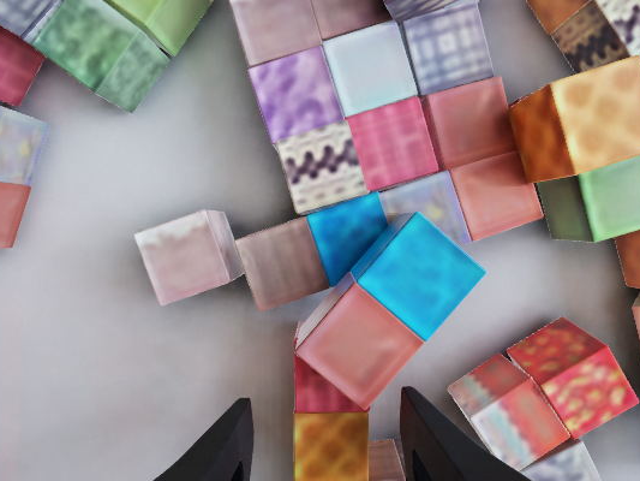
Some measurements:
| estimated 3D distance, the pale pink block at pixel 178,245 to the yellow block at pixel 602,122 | 10.2 cm |
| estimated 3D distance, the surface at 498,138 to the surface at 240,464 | 10.2 cm |
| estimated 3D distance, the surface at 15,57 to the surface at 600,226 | 16.6 cm |
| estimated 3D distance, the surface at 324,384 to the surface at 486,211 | 6.2 cm |
